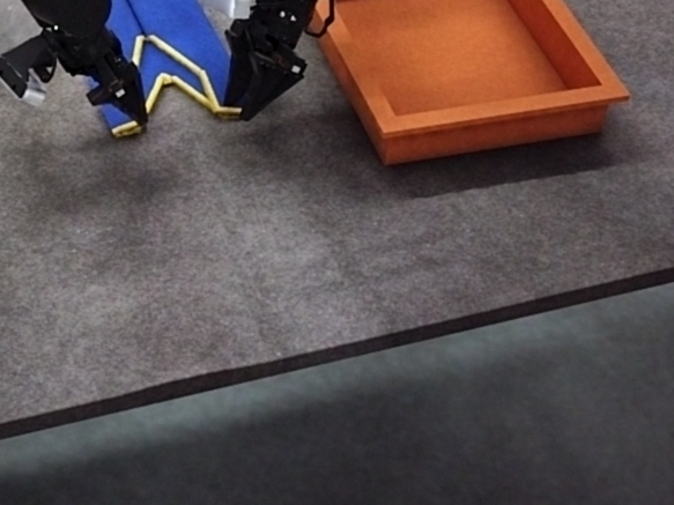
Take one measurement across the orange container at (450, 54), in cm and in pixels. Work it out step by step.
Physical size ~ 28.2 cm
Edges: (327, 57), (574, 18)
Size in pixels = sqrt((574 - 327)**2 + (57 - 18)**2) = 250 px
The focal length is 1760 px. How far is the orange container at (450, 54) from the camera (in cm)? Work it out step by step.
Depth = focal length * physical size / size in pixels = 1760 * 28.2 / 250 = 198.5 cm
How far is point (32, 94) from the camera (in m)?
1.803
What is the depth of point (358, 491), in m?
2.474
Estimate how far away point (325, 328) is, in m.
1.710
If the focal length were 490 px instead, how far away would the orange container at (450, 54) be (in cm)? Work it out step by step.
Depth = focal length * physical size / size in pixels = 490 * 28.2 / 250 = 55.3 cm
